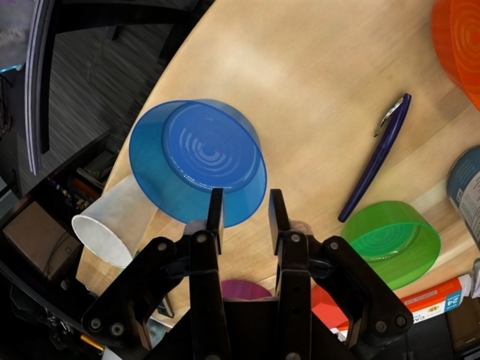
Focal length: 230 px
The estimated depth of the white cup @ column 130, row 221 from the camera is twenty-one centimetres.
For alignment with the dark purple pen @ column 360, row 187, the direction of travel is right.
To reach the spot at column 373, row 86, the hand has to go right.
